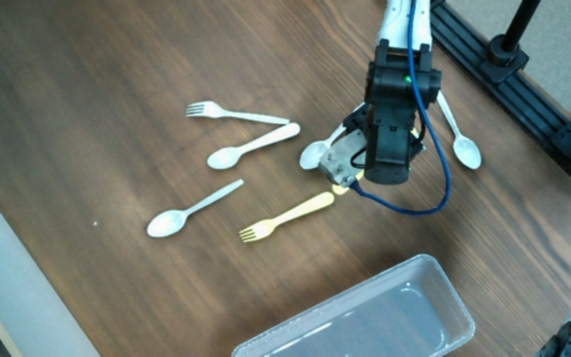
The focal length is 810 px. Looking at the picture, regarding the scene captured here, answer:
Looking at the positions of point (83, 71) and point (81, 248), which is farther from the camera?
point (83, 71)

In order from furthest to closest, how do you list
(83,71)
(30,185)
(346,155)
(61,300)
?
(83,71) > (30,185) > (61,300) > (346,155)

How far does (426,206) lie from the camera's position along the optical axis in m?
1.261

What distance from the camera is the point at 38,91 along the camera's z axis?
1.328 meters

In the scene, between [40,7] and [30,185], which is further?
[40,7]

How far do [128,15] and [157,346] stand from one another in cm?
57.1

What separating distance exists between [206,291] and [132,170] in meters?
0.231

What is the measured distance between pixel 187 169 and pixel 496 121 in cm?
50.4

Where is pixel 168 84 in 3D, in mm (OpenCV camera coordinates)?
(-193, -155, 1337)

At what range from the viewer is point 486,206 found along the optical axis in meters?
1.262

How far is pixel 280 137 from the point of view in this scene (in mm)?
1292

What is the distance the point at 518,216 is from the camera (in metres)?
1.257

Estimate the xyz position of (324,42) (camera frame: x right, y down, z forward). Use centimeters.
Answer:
(6.6, -23.0, 137.5)

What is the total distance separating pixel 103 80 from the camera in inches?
52.67

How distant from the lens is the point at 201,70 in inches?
53.09

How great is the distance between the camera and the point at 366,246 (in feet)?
4.045

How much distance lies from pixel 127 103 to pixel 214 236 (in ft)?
0.888

